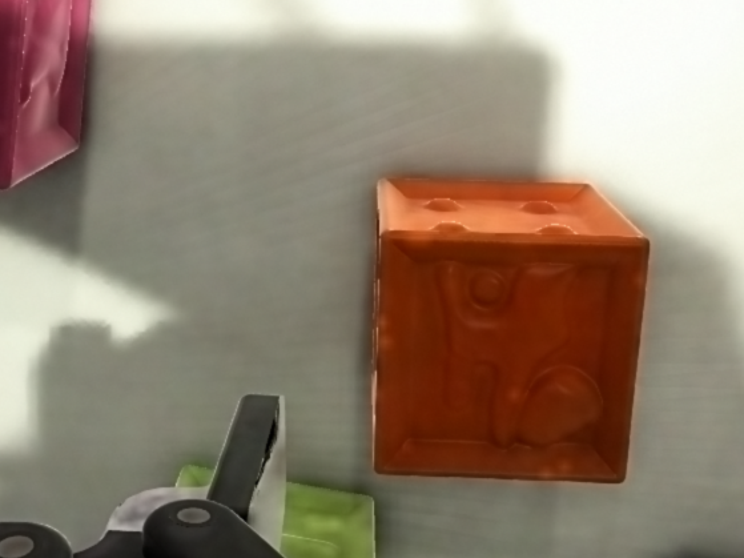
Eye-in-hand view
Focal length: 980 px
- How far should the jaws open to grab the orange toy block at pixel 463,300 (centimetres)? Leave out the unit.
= 5.4
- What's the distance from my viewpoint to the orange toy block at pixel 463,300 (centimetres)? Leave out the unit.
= 20.1
